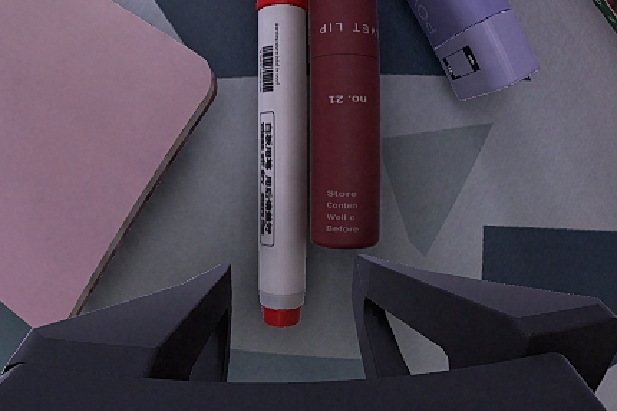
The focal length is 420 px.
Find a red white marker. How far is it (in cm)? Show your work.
Location: (283, 250)
Edge pixels: (282, 4), (282, 327)
Span in the image = 327 - 4 = 323 px
Actual span ≈ 10.2 cm
Depth = focal length × actual span / span in the image = 420 × 10.2 / 323 = 13.3 cm
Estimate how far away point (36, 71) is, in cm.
11.3
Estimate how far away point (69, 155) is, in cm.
11.5
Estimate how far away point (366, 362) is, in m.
0.100
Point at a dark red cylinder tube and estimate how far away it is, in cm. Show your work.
Location: (343, 213)
Edge pixels: (310, 98), (381, 97)
Span in the image = √((381 - 310)² + (98 - 97)²) = 71 px
Actual span ≈ 2.2 cm
Depth = focal length × actual span / span in the image = 420 × 2.2 / 71 = 13.0 cm
